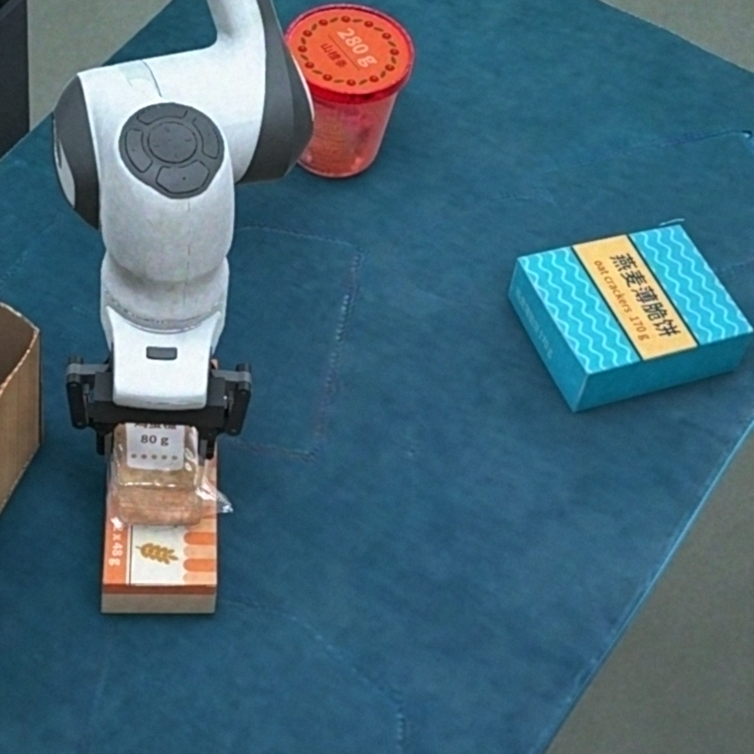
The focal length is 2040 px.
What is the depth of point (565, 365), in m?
1.71
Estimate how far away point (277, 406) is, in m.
1.70
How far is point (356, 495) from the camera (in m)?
1.65
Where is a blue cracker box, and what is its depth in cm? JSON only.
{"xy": [598, 347], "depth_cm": 169.3}
